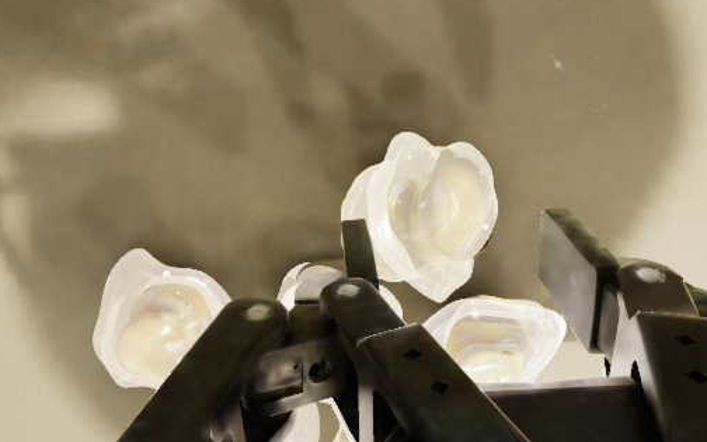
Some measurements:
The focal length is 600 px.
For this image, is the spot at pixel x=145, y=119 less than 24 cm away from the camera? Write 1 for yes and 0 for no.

1

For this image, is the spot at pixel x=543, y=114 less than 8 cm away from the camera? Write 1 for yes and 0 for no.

0

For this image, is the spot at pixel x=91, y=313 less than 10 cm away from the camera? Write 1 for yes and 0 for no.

0

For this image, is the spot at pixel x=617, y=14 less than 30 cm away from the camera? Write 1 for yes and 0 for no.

1

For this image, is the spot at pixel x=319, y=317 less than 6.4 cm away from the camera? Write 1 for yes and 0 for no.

0

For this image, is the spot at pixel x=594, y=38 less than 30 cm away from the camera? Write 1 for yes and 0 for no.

1

